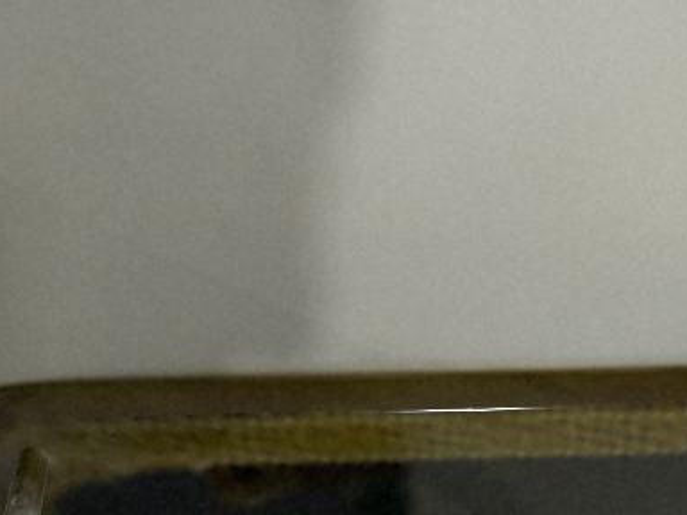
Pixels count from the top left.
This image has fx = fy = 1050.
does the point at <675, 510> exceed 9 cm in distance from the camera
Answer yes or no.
yes
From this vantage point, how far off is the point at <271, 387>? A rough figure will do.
17 cm
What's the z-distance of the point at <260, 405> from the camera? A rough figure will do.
17 cm
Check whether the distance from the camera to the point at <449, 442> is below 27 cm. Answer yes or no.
yes
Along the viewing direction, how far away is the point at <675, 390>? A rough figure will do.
17 cm
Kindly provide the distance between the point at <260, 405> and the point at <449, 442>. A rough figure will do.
3 cm
